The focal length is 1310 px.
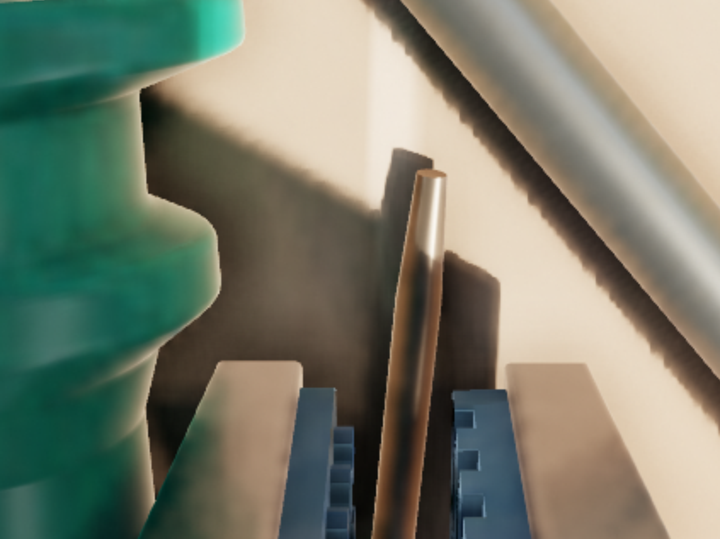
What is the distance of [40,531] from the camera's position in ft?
0.22

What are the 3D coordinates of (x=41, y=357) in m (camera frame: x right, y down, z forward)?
(-0.015, 0.004, 0.063)

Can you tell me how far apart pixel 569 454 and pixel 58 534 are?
1.06 inches

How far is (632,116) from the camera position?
0.07m

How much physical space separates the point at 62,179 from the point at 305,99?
0.02 meters

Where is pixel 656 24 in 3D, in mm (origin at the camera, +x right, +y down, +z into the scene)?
(16, -14, 72)

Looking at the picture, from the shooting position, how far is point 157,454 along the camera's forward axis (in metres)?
0.09

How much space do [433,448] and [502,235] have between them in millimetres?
16

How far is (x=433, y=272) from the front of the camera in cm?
7.7

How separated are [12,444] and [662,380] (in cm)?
3.9

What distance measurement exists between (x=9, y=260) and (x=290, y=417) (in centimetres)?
1.6

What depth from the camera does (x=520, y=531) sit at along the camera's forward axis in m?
0.06

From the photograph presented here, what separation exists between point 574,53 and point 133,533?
35mm

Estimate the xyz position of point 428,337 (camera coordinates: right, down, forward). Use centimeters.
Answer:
(0.4, 0.4, 7.8)

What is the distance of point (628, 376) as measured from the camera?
0.08m

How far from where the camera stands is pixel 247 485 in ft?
0.20

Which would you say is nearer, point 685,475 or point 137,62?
point 137,62

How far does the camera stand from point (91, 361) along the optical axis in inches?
2.55

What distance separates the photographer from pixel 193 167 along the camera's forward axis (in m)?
0.08

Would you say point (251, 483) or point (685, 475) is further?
point (685, 475)

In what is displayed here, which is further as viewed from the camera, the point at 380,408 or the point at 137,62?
the point at 380,408
